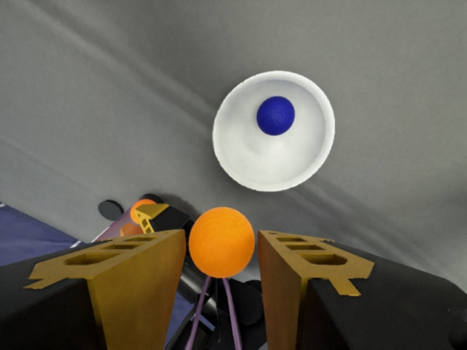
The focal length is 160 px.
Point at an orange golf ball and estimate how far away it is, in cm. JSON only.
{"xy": [222, 240], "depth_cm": 7.9}
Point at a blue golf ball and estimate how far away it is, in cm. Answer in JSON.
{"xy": [272, 115], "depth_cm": 15.1}
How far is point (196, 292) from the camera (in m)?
0.210
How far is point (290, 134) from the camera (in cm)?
19.2
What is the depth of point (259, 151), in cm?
20.6
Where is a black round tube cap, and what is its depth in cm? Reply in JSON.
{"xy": [111, 211], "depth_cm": 27.8}
